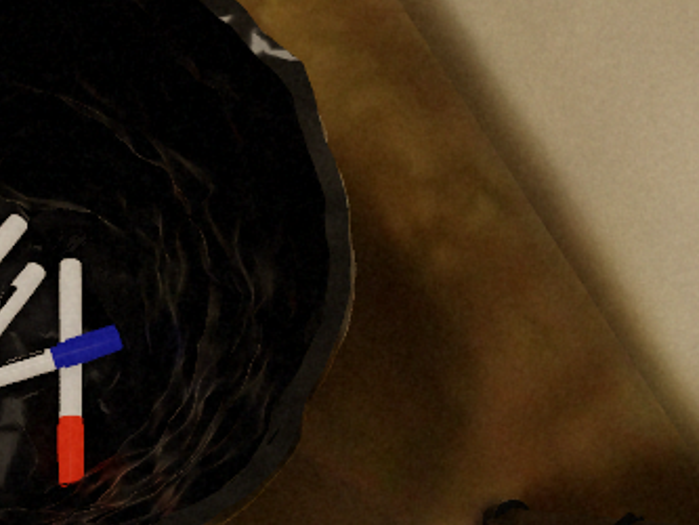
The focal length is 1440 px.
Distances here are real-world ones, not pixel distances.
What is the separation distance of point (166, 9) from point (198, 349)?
0.202m

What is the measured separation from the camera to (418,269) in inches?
37.94

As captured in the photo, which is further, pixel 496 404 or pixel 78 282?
pixel 496 404

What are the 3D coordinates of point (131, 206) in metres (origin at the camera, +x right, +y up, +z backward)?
(-0.124, 0.032, -0.821)

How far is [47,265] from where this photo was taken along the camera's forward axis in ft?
2.935

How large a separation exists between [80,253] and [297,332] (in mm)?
274

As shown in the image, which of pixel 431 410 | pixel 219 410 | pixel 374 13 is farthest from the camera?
pixel 374 13

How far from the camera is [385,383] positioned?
93.8cm

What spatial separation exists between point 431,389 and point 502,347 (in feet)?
0.194

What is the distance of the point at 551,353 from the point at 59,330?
329 mm

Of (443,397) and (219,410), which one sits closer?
(219,410)

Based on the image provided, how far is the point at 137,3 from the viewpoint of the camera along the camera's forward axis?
670 millimetres

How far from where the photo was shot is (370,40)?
0.996 metres

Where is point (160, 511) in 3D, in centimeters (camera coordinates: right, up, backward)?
(-8.0, -10.5, -60.6)

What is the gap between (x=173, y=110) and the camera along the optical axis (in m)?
0.710

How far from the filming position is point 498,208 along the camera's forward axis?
990mm

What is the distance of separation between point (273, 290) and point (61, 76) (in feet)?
0.548

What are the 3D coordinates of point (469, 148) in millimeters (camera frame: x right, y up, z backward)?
(82, 79, -995)

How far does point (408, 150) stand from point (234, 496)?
44.0 cm

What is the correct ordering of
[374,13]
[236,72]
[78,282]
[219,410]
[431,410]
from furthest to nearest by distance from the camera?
[374,13]
[431,410]
[78,282]
[219,410]
[236,72]

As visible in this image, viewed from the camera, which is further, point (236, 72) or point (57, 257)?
point (57, 257)

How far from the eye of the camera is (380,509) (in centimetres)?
91.7

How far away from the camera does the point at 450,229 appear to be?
97.7cm
